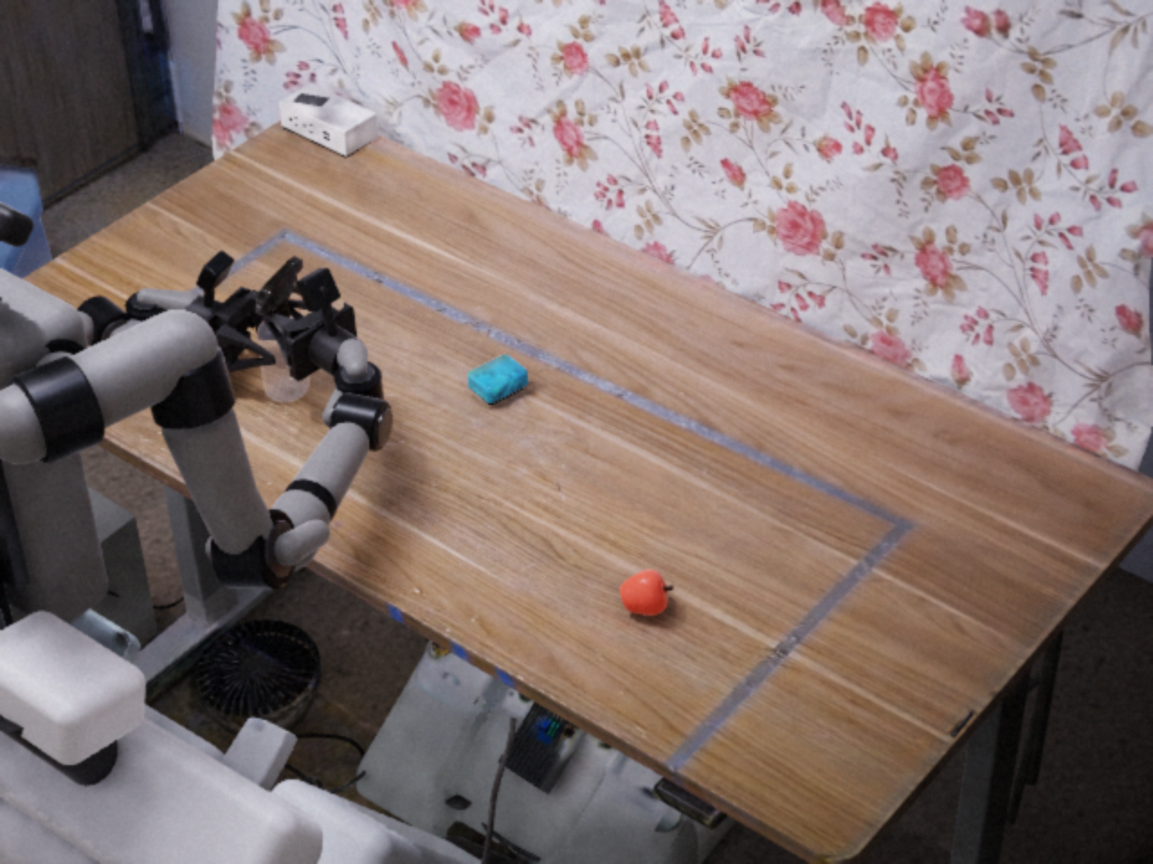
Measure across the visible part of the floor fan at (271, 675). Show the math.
Actual size: about 21.2 cm
Opposite edges: (194, 683), (322, 670)
Size in pixels = sqrt((322 - 194)^2 + (683 - 670)^2) = 129 px
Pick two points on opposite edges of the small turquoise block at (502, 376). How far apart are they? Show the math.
Actual size: about 7.2 cm
Opposite edges: (474, 391), (523, 367)
Size in pixels = sqrt((523 - 474)^2 + (391 - 367)^2) = 55 px
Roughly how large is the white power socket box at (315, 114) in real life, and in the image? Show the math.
Actual size: about 15.0 cm
Opposite edges: (283, 99), (370, 140)
Size in pixels = sqrt((370 - 283)^2 + (140 - 99)^2) = 96 px
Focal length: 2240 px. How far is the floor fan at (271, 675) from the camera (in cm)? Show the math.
Distance from the camera = focal length * actual size / size in pixels = 2240 * 21.2 / 129 = 368.1 cm
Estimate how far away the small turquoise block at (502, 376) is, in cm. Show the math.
Distance from the camera = focal length * actual size / size in pixels = 2240 * 7.2 / 55 = 293.2 cm
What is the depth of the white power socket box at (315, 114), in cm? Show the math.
Distance from the camera = focal length * actual size / size in pixels = 2240 * 15.0 / 96 = 350.0 cm
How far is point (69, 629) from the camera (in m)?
2.411
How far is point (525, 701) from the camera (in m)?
3.537
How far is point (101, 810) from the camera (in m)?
2.459
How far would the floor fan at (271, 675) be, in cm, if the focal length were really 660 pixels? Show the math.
Distance from the camera = focal length * actual size / size in pixels = 660 * 21.2 / 129 = 108.5 cm
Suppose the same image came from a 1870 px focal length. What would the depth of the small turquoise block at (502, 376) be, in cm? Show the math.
Distance from the camera = focal length * actual size / size in pixels = 1870 * 7.2 / 55 = 244.8 cm
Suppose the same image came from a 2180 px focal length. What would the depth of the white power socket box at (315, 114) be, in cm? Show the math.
Distance from the camera = focal length * actual size / size in pixels = 2180 * 15.0 / 96 = 340.6 cm
